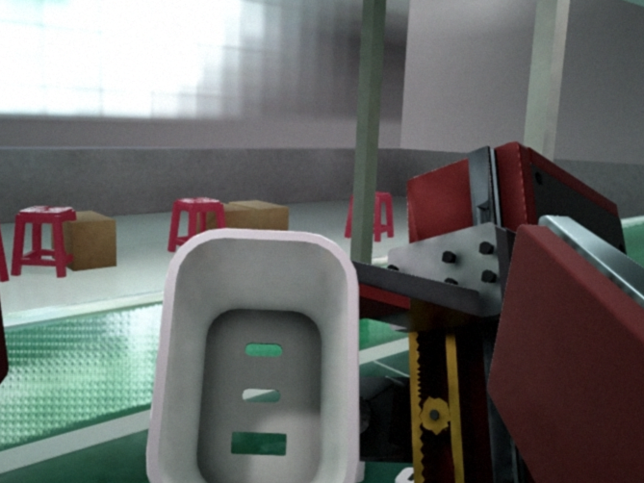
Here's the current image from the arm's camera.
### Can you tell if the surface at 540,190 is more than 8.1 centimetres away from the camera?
yes

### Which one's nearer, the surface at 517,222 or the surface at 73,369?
the surface at 517,222

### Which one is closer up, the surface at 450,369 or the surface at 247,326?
the surface at 247,326

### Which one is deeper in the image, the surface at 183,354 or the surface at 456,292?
the surface at 456,292

